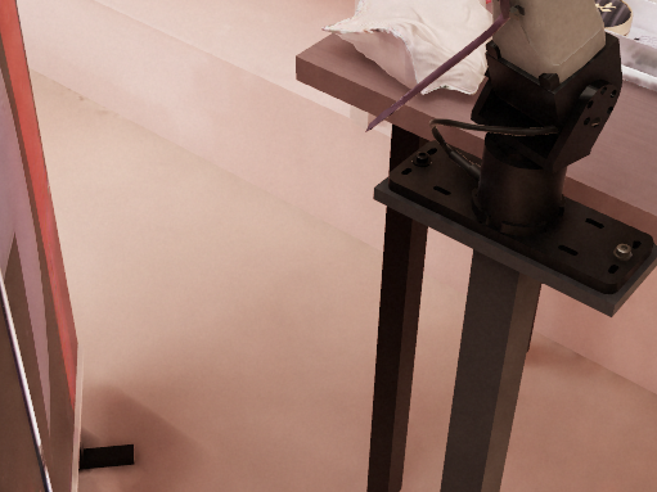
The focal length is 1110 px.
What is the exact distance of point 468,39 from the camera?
100.8cm

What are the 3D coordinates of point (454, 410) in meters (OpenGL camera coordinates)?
(0.112, -0.146, -0.980)

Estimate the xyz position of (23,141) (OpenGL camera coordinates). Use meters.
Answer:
(-0.345, 0.118, -1.258)

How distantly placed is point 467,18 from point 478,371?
13.08 inches

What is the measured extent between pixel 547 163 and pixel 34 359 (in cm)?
67.6

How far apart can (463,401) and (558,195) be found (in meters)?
0.24

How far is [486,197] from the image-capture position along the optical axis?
81.2cm

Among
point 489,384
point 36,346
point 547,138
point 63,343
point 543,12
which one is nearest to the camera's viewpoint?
point 543,12

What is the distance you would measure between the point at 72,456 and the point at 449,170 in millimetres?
821

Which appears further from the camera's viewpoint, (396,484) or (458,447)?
(396,484)

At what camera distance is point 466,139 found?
37.82 inches

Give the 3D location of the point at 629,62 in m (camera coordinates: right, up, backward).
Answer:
(0.277, 0.169, -1.019)

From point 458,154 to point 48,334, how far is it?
2.202 feet

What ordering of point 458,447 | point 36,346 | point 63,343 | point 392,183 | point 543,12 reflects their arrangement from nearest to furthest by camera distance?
point 543,12, point 392,183, point 458,447, point 36,346, point 63,343

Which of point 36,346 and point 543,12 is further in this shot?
point 36,346

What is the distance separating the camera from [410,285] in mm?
1280

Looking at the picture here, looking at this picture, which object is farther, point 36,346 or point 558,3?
point 36,346

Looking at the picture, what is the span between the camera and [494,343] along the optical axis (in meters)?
0.90

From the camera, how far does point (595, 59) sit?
2.412 feet

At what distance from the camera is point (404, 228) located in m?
1.22

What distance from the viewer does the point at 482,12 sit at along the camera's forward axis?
41.30 inches

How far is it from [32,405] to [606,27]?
27.53 inches

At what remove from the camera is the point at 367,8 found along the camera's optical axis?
3.395 feet
